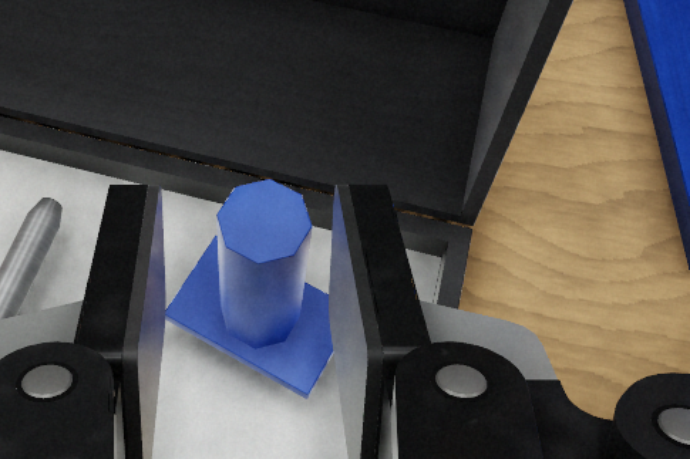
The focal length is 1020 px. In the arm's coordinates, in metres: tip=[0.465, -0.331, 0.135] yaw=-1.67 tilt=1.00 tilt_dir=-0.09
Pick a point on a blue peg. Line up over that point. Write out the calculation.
Blue peg: pixel (266, 233)
Going straight down, the gripper lands at: (246, 350)
Error right in the image ≈ 0.002 m
Error up in the image ≈ 0.005 m
Image right, in the arm's axes = (cos(yaw), sin(yaw)) = (cos(-1.67), sin(-1.67)) = (-0.099, -0.995)
Image up, in the arm's axes = (-sin(yaw), cos(yaw)) = (0.995, -0.099)
Move = error right · image right + error up · image up = 0.002 · (-0.099, -0.995) + 0.005 · (0.995, -0.099) = (0.005, -0.002) m
New position = tip + move = (0.465, -0.331) + (0.005, -0.002) = (0.470, -0.333) m
Distance to move = √(0.005² + (-0.002)²) = 0.005 m
Lined up before moving (within 0.02 m)? 0.005 < 0.02, so yes
